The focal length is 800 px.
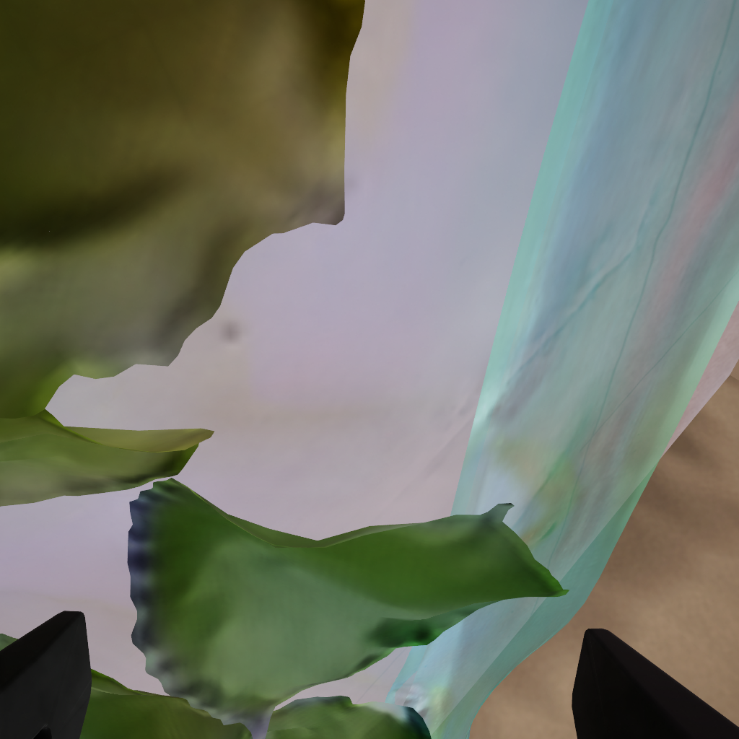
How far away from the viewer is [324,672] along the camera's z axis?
128 millimetres

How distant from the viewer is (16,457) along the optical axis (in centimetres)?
8.9

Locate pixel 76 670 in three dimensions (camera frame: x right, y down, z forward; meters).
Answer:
(-0.039, 0.040, 0.106)

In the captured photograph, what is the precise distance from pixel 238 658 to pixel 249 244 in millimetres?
88

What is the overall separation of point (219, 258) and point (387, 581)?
59 millimetres

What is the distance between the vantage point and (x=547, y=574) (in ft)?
0.32

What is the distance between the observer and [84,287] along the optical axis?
5.7 cm

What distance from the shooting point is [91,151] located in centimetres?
5.5

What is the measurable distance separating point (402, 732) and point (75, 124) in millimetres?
143

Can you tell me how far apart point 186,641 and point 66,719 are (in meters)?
0.02

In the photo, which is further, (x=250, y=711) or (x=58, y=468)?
(x=250, y=711)

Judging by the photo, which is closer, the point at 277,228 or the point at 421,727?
the point at 277,228

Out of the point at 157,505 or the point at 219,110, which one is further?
the point at 157,505

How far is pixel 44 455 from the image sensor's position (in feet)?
0.29

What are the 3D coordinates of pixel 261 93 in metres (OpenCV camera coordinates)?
(-0.008, -0.020, 0.057)

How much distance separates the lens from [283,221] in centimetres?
6.1

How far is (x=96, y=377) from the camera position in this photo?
0.199 feet
